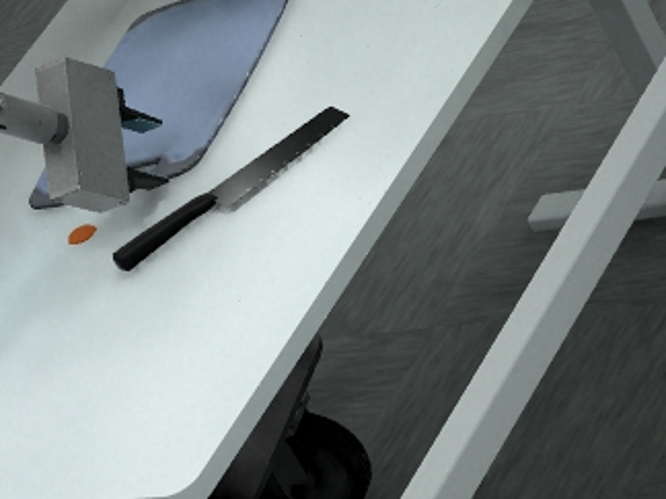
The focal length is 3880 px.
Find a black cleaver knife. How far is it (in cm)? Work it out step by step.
Pixel: (233, 194)
Edge pixels: (117, 265), (343, 112)
Apparent span = √((343 - 117)² + (265 - 112)²) = 273 px
True span ≈ 30.2 cm
Depth = focal length · true span / apparent span = 3880 · 30.2 / 273 = 429.2 cm
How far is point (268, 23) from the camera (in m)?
4.47
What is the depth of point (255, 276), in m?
4.02
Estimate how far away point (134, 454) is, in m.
3.84
